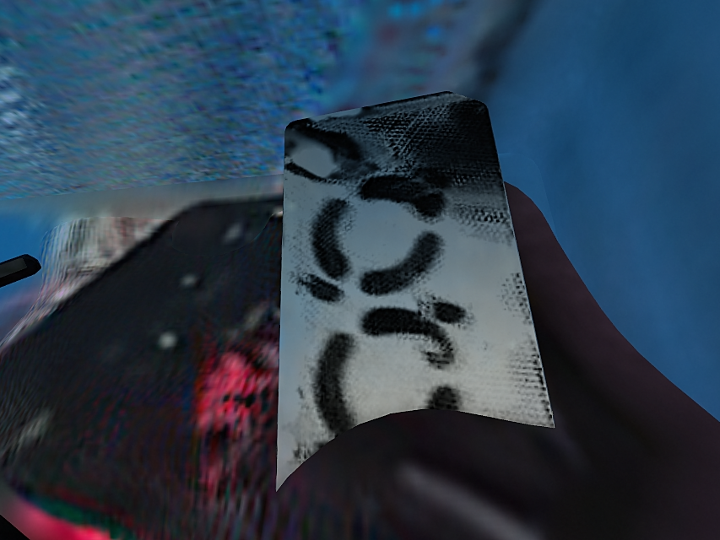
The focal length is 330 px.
### What depth would a depth sensor at the camera report for the spot at pixel (278,336)? I need it in millimetres.
134 mm.

### What is the depth value of the spot at pixel (457,273)? I need it in millimetres.
89 mm.

### Tell me the distance from the camera to the spot at pixel (513,368). I need it in millimetres.
79 mm.

### The spot at pixel (497,501) is how far from the camera? I need it in millimetres.
63 mm.

